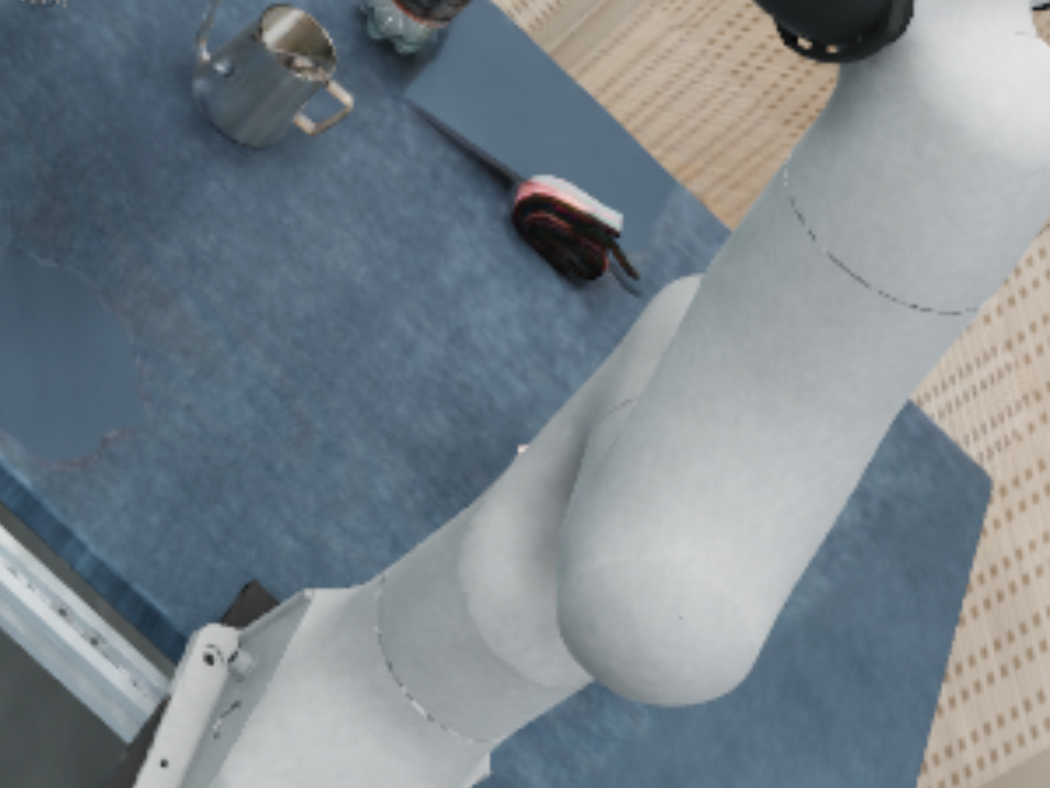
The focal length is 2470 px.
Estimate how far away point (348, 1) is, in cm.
187.6
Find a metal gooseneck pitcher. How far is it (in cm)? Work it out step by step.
Position in the image: (267, 75)
Edge pixels: (213, 128), (294, 7)
Span in the image = sqrt((294 - 213)^2 + (128 - 7)^2) = 146 px
True span: about 10.0 cm
Depth = focal length * true span / span in the image = 2470 * 10.0 / 146 = 169.2 cm
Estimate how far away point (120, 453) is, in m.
1.47
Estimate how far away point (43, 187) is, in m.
1.56
